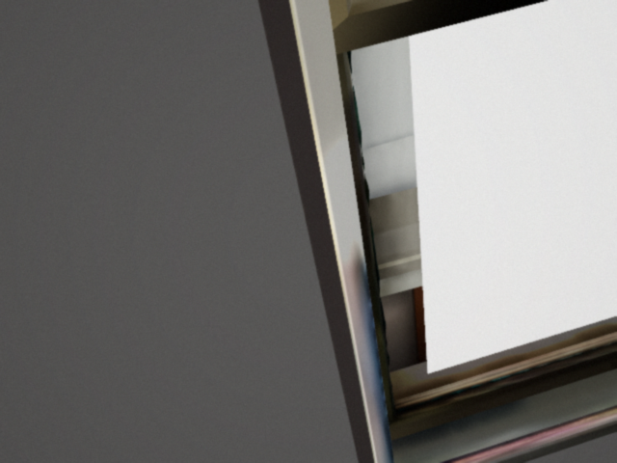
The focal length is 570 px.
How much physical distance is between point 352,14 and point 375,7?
2.0 centimetres

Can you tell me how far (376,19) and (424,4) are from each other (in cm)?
4.1

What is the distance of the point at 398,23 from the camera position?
0.46 metres

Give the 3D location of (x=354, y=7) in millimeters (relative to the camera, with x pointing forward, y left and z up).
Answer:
(453, -36, 177)

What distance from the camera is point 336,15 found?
44.9 centimetres

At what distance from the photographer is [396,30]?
18.38 inches

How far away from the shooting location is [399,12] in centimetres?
45.8

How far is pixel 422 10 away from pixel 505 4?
0.07 metres

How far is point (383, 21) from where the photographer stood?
1.510 ft

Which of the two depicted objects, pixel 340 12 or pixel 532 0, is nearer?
pixel 340 12

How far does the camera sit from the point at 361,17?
0.45 metres

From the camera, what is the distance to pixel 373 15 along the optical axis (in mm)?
456

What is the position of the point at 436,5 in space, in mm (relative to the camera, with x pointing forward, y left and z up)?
(462, -103, 182)

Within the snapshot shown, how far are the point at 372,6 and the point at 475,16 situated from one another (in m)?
0.09

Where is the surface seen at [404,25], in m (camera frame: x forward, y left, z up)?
(0.466, -0.078, 0.167)

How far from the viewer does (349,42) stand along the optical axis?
0.46m

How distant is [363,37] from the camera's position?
18.27 inches

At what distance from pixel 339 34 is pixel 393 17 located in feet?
0.15

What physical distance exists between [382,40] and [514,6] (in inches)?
4.55
